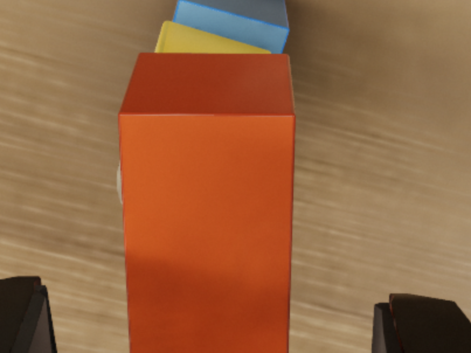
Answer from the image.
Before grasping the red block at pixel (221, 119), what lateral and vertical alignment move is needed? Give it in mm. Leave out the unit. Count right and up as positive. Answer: 1, 34
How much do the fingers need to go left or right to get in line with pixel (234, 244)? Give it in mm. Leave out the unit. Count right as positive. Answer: 3
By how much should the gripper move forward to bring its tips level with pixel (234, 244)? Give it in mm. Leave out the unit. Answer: 10
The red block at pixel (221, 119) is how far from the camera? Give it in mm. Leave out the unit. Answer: 144
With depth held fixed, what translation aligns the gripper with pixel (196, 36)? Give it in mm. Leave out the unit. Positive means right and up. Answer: -7, 21
